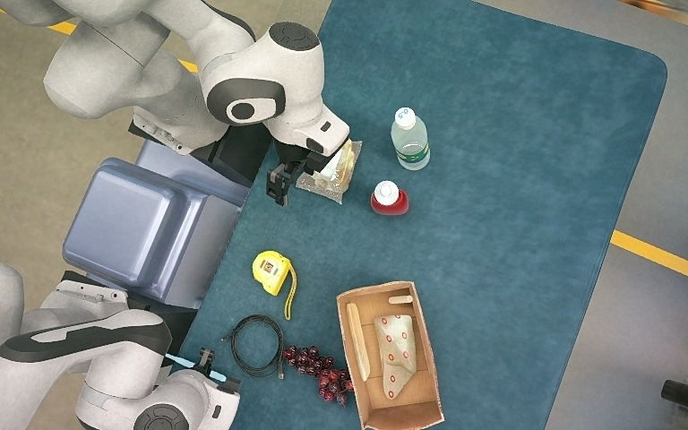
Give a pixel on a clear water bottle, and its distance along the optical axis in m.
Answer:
(412, 159), 1.005 m

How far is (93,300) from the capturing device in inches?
41.72

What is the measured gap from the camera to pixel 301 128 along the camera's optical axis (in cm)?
81.2

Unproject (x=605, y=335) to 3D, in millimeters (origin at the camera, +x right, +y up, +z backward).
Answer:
(833, -384, -1681)

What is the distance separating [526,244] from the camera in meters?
1.033

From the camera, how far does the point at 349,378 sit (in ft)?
3.403

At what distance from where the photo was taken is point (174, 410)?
28.42 inches

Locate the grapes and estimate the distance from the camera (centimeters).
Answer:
(299, 361), 102.0 centimeters

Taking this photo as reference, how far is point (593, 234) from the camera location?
1.019m

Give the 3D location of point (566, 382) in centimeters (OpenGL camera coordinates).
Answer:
(70.7, -53.1, -167.6)

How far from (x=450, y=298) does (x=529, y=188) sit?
10.66 inches

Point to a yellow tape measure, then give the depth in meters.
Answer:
(275, 272), 1.056 meters

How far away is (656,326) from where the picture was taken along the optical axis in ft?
5.462

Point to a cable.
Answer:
(269, 321)

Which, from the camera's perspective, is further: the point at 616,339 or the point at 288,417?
the point at 616,339

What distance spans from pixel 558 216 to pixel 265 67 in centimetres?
64.7

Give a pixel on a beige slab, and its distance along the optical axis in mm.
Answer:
(365, 366), 960 mm

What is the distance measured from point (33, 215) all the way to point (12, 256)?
17.3 centimetres

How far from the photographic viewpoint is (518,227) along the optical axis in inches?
40.93

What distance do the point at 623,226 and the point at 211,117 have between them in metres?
1.368

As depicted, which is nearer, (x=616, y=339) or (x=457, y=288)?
(x=457, y=288)

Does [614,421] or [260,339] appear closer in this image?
[260,339]
